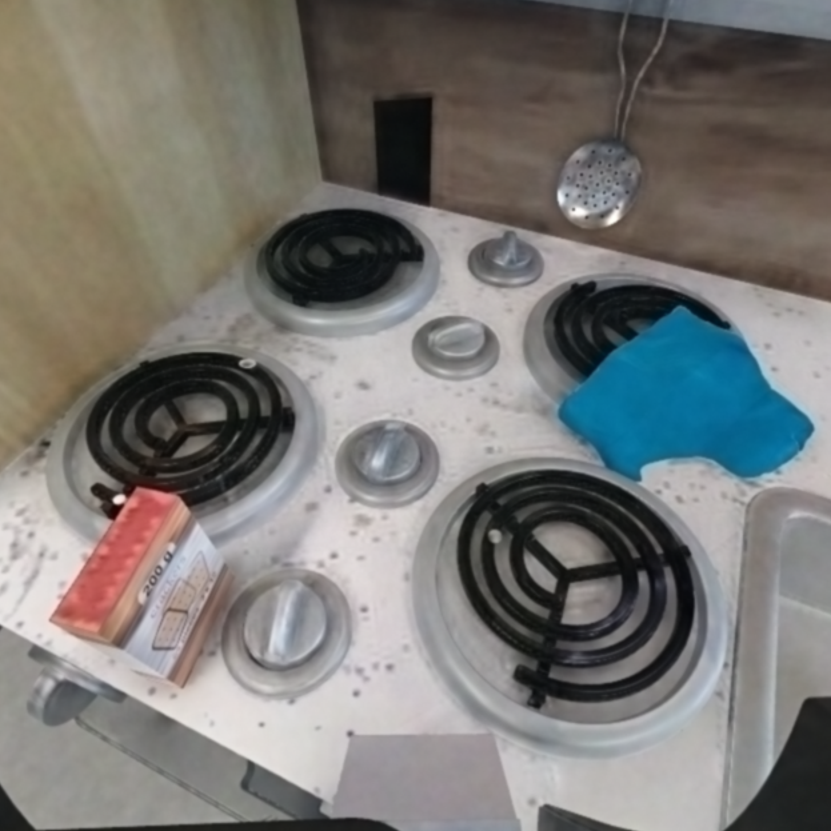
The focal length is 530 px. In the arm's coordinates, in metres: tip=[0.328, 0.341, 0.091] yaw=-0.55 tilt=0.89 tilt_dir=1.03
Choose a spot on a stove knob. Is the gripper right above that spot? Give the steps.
Stove knob: pixel (291, 614)
Where the gripper would land: (411, 830)
Offset right in the image ≈ -0.046 m
Offset up in the image ≈ 0.071 m
Image right, in the arm's axes = (cos(yaw), sin(yaw)) = (cos(-0.55), sin(-0.55)) = (0.853, -0.523)
Image up, in the arm's axes = (-sin(yaw), cos(yaw)) = (0.523, 0.853)
Move = offset right × image right + offset up × image up = -0.046 × (0.853, -0.523) + 0.071 × (0.523, 0.853) = (-0.002, 0.085) m
Goal = tip + move = (0.328, 0.341) + (-0.002, 0.085) = (0.326, 0.426) m
Length of the move = √((-0.002)² + 0.085²) = 0.085 m
Lined up (within 0.02 m)? 0.085 ≥ 0.02, so no
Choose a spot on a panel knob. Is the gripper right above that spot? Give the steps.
Panel knob: pixel (48, 696)
Where the gripper would land: (411, 830)
Offset right in the image ≈ -0.167 m
Offset up in the image ≈ 0.057 m
Image right, in the arm's axes = (cos(yaw), sin(yaw)) = (cos(-0.55), sin(-0.55)) = (0.853, -0.523)
Image up, in the arm's axes = (-sin(yaw), cos(yaw)) = (0.523, 0.853)
Move = offset right × image right + offset up × image up = -0.167 × (0.853, -0.523) + 0.057 × (0.523, 0.853) = (-0.113, 0.136) m
Goal = tip + move = (0.328, 0.341) + (-0.113, 0.136) = (0.215, 0.477) m
Length of the move = √((-0.113)² + 0.136²) = 0.177 m
Lined up (within 0.02 m)? 0.177 ≥ 0.02, so no
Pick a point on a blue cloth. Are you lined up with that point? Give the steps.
Blue cloth: pixel (662, 382)
Where the gripper would land: (411, 830)
Offset right in the image ≈ 0.133 m
Offset up in the image ≈ 0.186 m
Image right, in the arm's axes = (cos(yaw), sin(yaw)) = (cos(-0.55), sin(-0.55)) = (0.853, -0.523)
Image up, in the arm's axes = (-sin(yaw), cos(yaw)) = (0.523, 0.853)
Move = offset right × image right + offset up × image up = 0.133 × (0.853, -0.523) + 0.186 × (0.523, 0.853) = (0.211, 0.089) m
Goal = tip + move = (0.328, 0.341) + (0.211, 0.089) = (0.539, 0.430) m
Length of the move = √(0.211² + 0.089²) = 0.229 m
Lined up (within 0.02 m)? 0.229 ≥ 0.02, so no
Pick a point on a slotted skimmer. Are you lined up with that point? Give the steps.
Slotted skimmer: pixel (587, 158)
Where the gripper would land: (411, 830)
Offset right in the image ≈ 0.119 m
Offset up in the image ≈ 0.350 m
Image right, in the arm's axes = (cos(yaw), sin(yaw)) = (cos(-0.55), sin(-0.55)) = (0.853, -0.523)
Image up, in the arm's axes = (-sin(yaw), cos(yaw)) = (0.523, 0.853)
Move = offset right × image right + offset up × image up = 0.119 × (0.853, -0.523) + 0.350 × (0.523, 0.853) = (0.285, 0.236) m
Goal = tip + move = (0.328, 0.341) + (0.285, 0.236) = (0.613, 0.577) m
Length of the move = √(0.285² + 0.236²) = 0.370 m
Lined up (within 0.02 m)? 0.370 ≥ 0.02, so no
